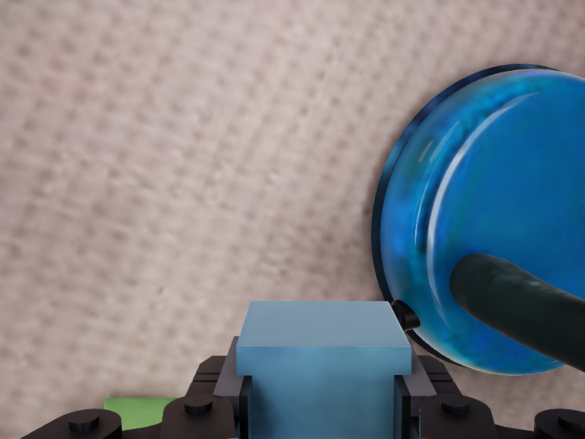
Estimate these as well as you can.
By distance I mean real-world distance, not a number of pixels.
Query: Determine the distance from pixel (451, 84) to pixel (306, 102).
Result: About 0.066 meters.
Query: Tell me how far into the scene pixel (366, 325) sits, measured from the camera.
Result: 0.139 meters or so.
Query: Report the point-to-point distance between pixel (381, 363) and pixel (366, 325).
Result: roughly 0.015 meters
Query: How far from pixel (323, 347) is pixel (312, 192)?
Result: The distance is about 0.143 meters.
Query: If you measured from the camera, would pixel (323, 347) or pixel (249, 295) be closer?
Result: Pixel (323, 347), by the look of it.
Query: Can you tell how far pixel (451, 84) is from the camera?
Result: The camera is 0.272 meters from pixel (451, 84).
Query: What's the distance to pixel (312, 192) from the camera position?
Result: The camera is 0.263 meters from pixel (312, 192).
